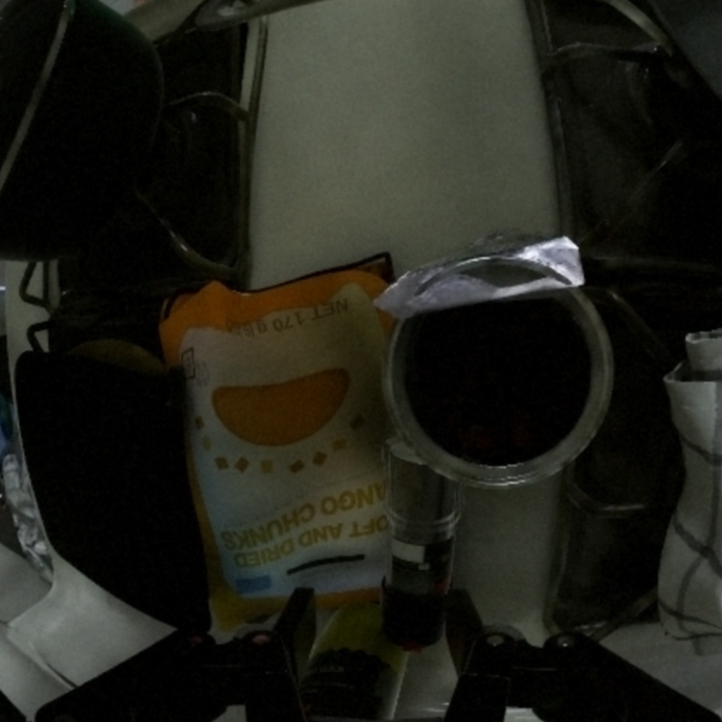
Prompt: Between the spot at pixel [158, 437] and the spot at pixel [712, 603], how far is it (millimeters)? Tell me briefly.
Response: Straight-line distance, the spot at pixel [712, 603] to the spot at pixel [158, 437]: 254 millimeters.

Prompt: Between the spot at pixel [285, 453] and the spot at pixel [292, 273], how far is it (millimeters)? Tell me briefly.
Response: Straight-line distance, the spot at pixel [292, 273] to the spot at pixel [285, 453]: 100 millimeters.

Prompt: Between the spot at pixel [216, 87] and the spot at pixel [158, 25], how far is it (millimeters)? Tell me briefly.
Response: Straight-line distance, the spot at pixel [158, 25] to the spot at pixel [216, 87]: 100 millimeters.

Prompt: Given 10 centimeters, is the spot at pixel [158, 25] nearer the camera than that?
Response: No

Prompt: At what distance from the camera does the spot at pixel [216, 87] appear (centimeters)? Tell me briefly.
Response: The spot at pixel [216, 87] sits 24.7 centimeters from the camera.

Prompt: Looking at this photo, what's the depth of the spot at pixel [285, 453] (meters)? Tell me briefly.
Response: The camera sees the spot at pixel [285, 453] at a depth of 0.186 meters.

